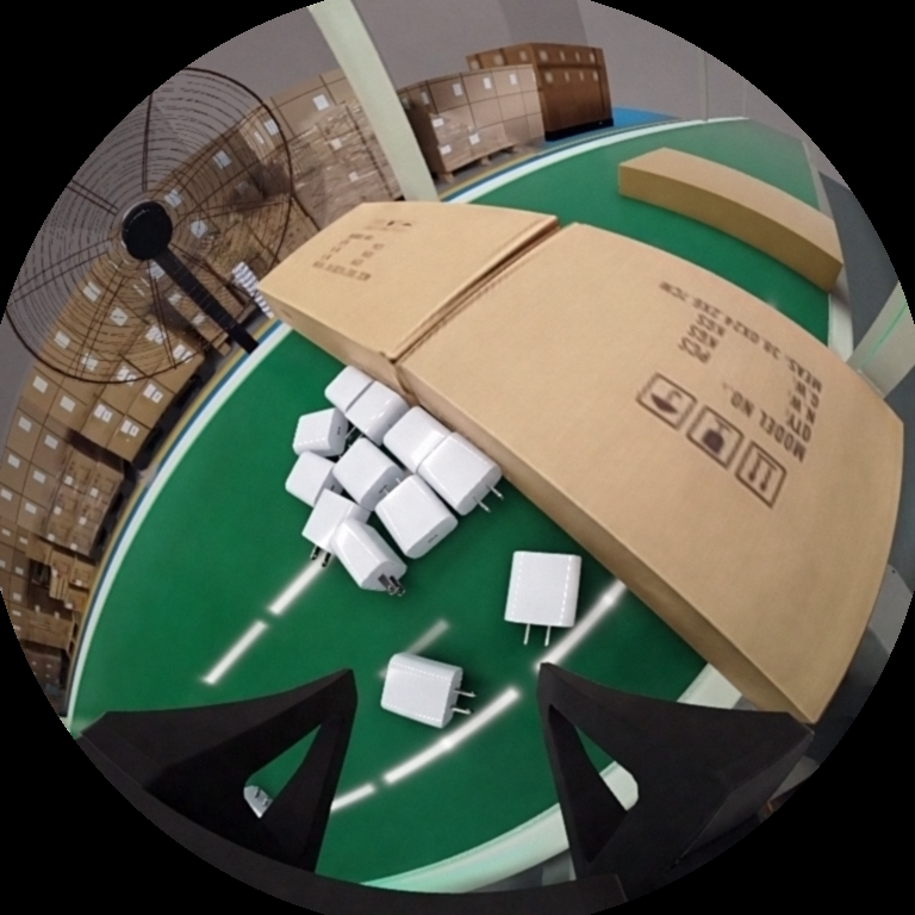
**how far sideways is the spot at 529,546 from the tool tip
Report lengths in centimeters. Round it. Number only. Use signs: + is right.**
+5

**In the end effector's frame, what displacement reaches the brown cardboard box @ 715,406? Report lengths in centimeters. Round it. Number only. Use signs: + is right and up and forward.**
(+15, +10, +6)

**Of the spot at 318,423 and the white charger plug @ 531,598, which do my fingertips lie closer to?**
white charger plug @ 531,598

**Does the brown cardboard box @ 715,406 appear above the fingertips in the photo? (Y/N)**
Y

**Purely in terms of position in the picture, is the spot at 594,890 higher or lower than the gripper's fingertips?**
lower

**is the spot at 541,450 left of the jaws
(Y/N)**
N

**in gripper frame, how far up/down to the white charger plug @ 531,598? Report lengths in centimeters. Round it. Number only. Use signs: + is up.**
-1

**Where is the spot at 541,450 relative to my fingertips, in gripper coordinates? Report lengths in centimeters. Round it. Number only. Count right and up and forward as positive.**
(+5, +7, +9)

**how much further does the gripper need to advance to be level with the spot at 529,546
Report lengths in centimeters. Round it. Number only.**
13

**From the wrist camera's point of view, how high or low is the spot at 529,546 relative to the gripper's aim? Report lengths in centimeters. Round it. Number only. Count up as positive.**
+1

